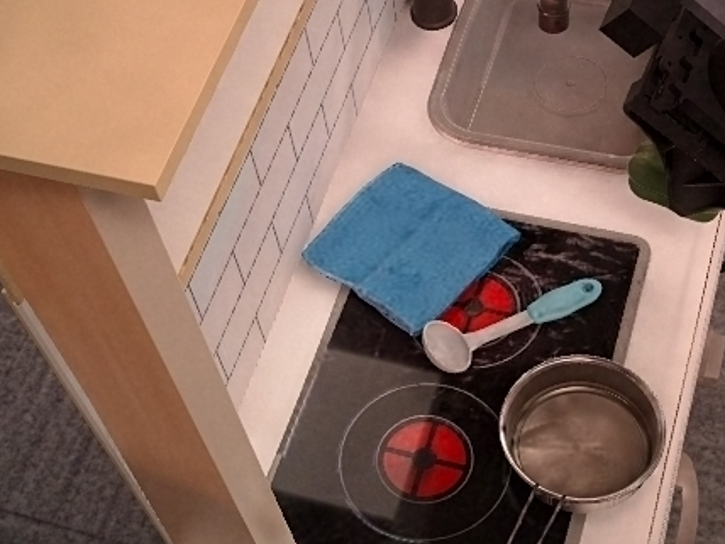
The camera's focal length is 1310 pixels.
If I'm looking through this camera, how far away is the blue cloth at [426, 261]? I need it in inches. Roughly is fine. 35 inches
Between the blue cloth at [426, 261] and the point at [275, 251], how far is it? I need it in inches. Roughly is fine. 4 inches
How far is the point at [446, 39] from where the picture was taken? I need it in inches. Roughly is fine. 40 inches
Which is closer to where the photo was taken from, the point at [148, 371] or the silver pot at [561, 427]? The point at [148, 371]
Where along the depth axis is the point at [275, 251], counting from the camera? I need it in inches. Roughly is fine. 34 inches
